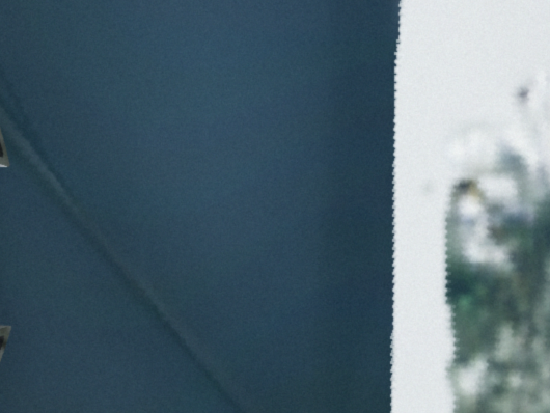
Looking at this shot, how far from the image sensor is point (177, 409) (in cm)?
28.3

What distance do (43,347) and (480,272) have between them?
18.5cm

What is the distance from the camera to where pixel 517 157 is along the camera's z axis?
1.264ft

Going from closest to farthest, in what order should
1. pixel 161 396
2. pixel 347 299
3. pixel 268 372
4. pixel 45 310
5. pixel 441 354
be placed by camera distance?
pixel 45 310 → pixel 161 396 → pixel 268 372 → pixel 347 299 → pixel 441 354

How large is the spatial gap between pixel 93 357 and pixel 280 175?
0.088m

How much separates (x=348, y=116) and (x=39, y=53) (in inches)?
4.59

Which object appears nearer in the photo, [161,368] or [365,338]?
[161,368]

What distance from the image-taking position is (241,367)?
0.297m

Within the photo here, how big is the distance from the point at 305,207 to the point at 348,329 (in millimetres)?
47

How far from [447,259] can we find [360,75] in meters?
0.081

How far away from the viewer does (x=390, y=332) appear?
338 millimetres

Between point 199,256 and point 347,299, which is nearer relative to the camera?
point 199,256

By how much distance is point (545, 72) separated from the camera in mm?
399

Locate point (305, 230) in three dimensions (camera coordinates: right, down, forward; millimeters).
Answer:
(11, 8, 315)

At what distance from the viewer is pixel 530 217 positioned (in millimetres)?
389

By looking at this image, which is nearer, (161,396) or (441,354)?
(161,396)

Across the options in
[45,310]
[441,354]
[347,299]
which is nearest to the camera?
[45,310]

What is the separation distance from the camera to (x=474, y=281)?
36.6cm

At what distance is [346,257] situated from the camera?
326mm

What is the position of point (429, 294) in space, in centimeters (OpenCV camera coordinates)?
(5.9, 3.4, 35.0)

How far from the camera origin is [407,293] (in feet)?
1.127

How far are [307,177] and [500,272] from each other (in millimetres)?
107

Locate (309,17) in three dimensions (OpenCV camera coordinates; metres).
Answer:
(0.012, -0.066, 0.320)
